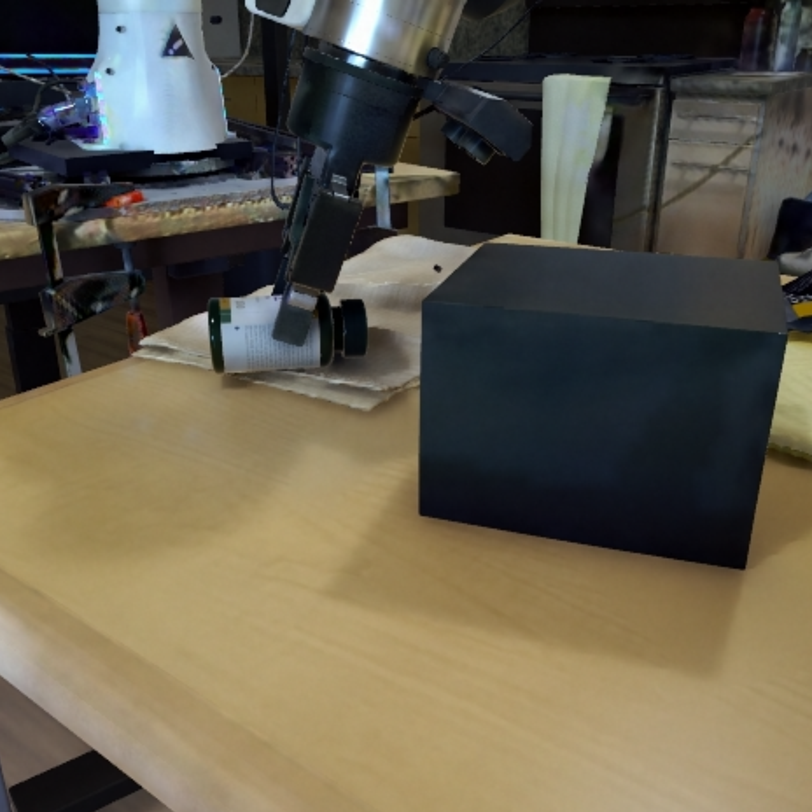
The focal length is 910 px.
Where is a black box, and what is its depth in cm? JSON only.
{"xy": [676, 396], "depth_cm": 37.8}
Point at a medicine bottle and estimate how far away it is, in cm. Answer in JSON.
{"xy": [247, 350], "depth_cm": 58.4}
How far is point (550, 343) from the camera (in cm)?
38.9
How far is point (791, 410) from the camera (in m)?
0.531
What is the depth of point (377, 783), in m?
0.290
